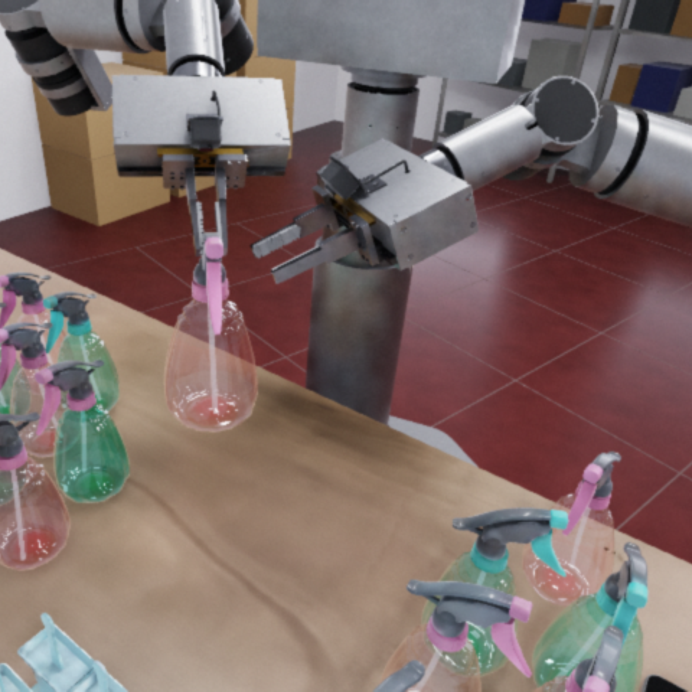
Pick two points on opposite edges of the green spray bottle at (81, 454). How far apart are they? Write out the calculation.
Real size ≈ 8.2 cm
Endpoints: (53, 459), (125, 448)
Apparent size = √((125 − 53)² + (459 − 448)²) = 73 px
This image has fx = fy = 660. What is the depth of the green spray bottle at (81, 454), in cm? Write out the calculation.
Distance = focal length × real size / apparent size = 660 × 8.2 / 73 = 74.1 cm
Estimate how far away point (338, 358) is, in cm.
106.8
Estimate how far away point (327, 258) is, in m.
0.540
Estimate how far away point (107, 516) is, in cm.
77.6
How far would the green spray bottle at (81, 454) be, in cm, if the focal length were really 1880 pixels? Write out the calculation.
Distance = focal length × real size / apparent size = 1880 × 8.2 / 73 = 211.2 cm
